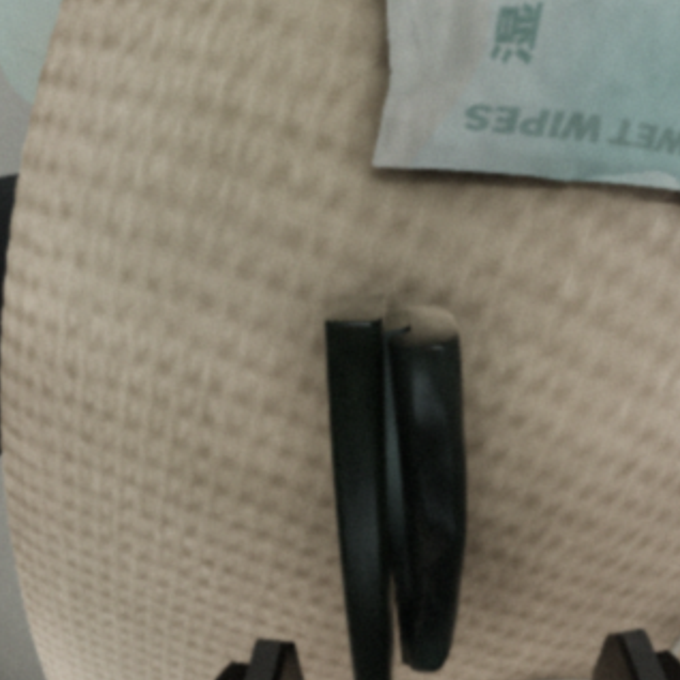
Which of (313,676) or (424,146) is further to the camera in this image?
(313,676)

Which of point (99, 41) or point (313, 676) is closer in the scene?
point (99, 41)

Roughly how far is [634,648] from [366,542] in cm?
6.0

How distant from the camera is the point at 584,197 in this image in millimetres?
112

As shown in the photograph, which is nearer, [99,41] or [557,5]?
[557,5]

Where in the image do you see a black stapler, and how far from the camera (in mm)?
(394, 433), 114 mm

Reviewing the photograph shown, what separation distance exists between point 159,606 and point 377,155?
0.182 m

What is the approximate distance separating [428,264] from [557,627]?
0.465ft

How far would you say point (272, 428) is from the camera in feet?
0.481

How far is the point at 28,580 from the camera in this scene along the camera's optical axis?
0.199 metres

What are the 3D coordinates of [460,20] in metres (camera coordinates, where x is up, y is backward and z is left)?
(0.063, -0.091, -0.022)

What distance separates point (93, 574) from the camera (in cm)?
18.7

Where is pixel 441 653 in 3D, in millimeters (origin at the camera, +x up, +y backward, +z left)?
(-87, -130, -25)

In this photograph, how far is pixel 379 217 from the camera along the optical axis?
121 mm

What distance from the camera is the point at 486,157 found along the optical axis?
0.104 m

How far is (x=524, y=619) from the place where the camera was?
6.49 inches

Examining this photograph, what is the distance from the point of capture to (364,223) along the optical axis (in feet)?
0.401

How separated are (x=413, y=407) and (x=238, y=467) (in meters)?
0.072
